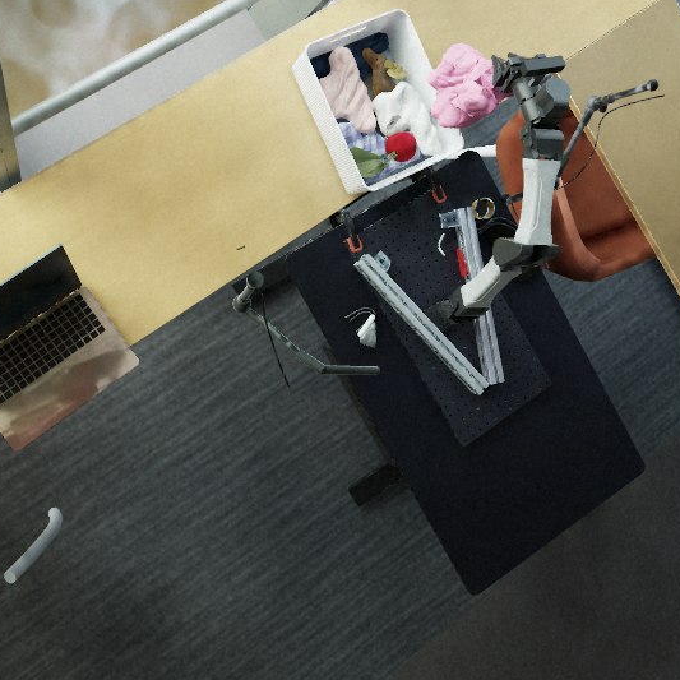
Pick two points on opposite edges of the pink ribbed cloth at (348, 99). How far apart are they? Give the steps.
Actual size: about 20.6 cm
Opposite edges: (330, 55), (362, 132)
Size in the image = sqrt((362 - 330)^2 + (132 - 55)^2) = 83 px
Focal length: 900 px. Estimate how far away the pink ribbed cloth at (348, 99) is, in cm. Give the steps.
Distance from the camera = focal length * actual size / size in the image = 900 * 20.6 / 83 = 223.4 cm
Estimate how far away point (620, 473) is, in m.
2.44
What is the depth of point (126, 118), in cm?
285.8
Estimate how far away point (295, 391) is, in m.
2.97
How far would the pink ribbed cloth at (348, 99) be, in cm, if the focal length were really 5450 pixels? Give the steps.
Distance from the camera = focal length * actual size / size in the image = 5450 * 20.6 / 83 = 1352.7 cm
